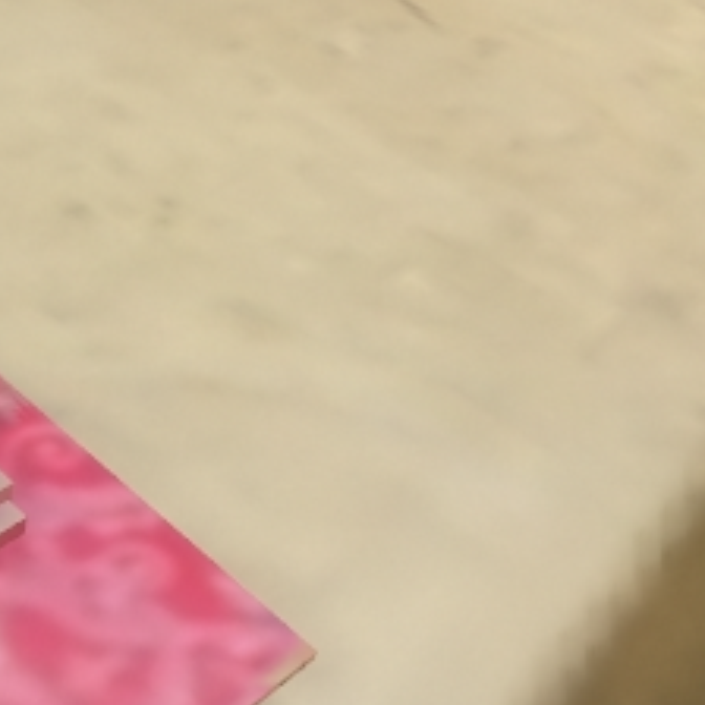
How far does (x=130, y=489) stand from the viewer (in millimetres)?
230

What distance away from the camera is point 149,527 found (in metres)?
0.225

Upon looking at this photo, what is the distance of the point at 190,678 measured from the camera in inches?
8.05

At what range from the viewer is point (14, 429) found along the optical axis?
23.3 centimetres
